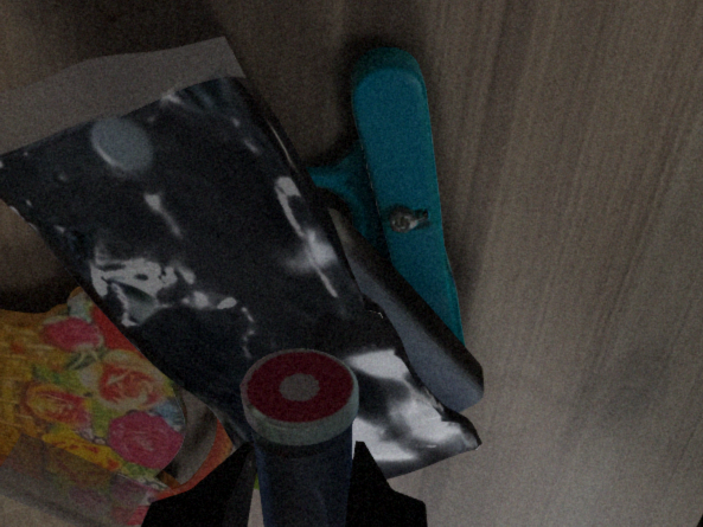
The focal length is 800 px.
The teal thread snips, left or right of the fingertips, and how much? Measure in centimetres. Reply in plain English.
The TCP must translate sideways to align with the teal thread snips, by 1.6 centimetres right.

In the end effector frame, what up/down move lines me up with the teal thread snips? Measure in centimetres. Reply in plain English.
For the arm to point straight at the teal thread snips, its up/down shift in the gripper's own frame is 7.5 centimetres up.

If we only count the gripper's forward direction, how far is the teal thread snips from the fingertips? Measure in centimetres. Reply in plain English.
The forward offset of the teal thread snips from the gripper's fingertips along the gripper's pointing direction is 3.3 centimetres.

